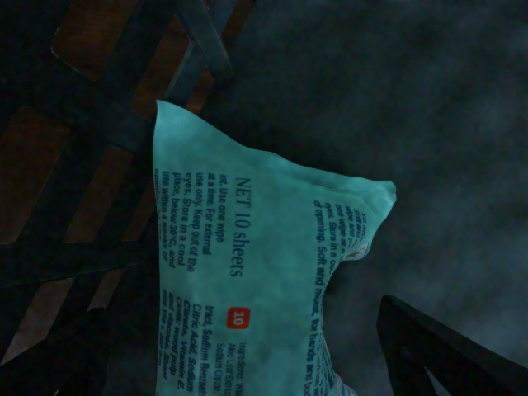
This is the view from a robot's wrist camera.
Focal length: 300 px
The in-plane displacement between the gripper axis and the spot at (501, 87) amounts to 4.0 inches to the right and 2.6 inches up.
The in-plane displacement between the gripper axis and the spot at (120, 350) amounts to 2.0 inches to the left and 1.1 inches down.
The in-plane displacement between the gripper axis and the spot at (16, 146) amounts to 4.8 inches to the left and 1.4 inches up.
